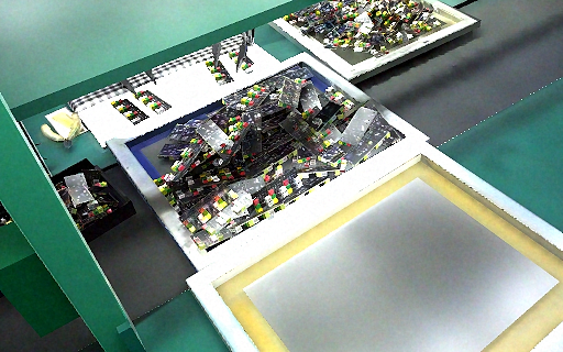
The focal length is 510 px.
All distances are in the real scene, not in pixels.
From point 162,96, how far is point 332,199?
52.8cm

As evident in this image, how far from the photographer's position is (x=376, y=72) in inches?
46.83

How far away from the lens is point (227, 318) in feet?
2.467

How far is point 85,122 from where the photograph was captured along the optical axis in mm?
1153

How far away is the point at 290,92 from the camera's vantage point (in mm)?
1082

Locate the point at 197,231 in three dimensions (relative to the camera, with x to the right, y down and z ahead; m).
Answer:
(-0.150, 0.099, 0.910)

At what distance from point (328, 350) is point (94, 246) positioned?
45.9cm

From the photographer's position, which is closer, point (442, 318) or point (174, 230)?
point (442, 318)

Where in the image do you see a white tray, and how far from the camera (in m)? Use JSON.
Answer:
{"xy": [359, 65], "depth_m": 1.224}

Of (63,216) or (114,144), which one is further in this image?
(114,144)

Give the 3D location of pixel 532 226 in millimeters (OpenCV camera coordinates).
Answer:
(402, 80, 818)

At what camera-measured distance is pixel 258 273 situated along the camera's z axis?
32.52 inches

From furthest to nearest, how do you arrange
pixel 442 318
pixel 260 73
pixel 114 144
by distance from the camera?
pixel 260 73, pixel 114 144, pixel 442 318

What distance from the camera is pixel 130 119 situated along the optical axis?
3.754 ft

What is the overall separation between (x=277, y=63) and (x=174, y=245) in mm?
550

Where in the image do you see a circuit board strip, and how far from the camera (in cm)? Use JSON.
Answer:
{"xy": [186, 161], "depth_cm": 100.1}

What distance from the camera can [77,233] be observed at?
574 mm

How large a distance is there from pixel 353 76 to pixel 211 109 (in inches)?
13.00

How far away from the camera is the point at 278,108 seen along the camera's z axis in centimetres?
106.4
